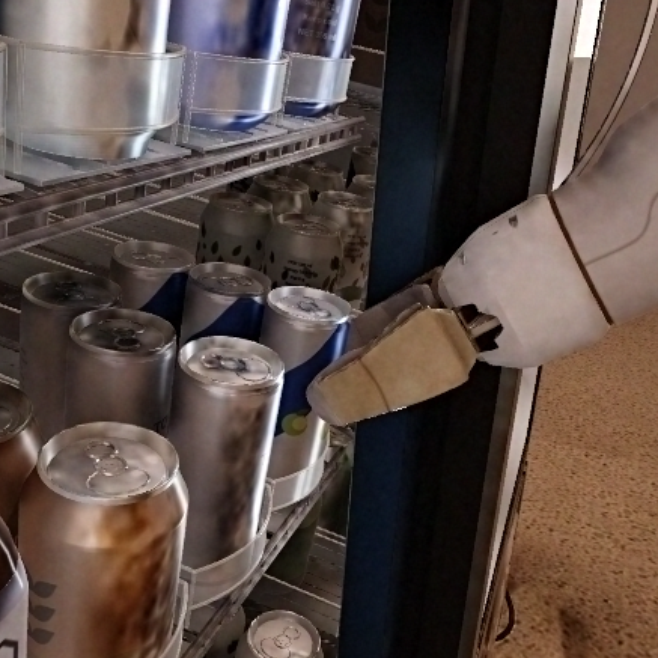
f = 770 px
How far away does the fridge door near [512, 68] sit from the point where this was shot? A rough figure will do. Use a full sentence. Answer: From the lens, the fridge door near [512, 68] is about 48 centimetres away.
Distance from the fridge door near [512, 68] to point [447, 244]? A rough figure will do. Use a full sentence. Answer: Measured point to point, point [447, 244] and the fridge door near [512, 68] are 12 centimetres apart.
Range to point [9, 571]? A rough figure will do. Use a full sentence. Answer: The photo places point [9, 571] at a depth of 21 centimetres.
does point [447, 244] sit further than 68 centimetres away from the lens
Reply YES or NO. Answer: NO
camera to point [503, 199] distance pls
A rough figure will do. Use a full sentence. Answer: The distance from the camera to point [503, 199] is 51 centimetres.
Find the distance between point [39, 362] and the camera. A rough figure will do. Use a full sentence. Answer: In camera coordinates, point [39, 362] has a depth of 41 centimetres.
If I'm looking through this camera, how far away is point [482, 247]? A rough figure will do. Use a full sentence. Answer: The camera is separated from point [482, 247] by 40 centimetres.
